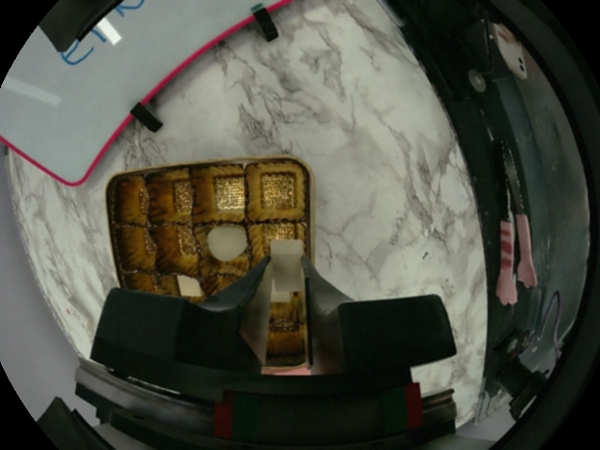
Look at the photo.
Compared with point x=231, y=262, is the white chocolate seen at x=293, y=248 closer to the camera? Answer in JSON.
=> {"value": true}
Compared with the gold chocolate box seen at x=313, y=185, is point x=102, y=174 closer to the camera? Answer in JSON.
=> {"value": false}
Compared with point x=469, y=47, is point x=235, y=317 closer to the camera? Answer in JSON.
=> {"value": true}
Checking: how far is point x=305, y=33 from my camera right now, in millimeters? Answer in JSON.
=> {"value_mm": 181}
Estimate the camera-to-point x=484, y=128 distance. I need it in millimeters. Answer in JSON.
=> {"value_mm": 201}
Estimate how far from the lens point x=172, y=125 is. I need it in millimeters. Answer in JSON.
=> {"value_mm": 193}
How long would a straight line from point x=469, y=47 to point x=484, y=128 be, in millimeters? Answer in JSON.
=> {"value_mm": 107}
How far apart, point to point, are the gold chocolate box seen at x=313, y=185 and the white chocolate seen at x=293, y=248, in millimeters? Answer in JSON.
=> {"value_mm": 45}
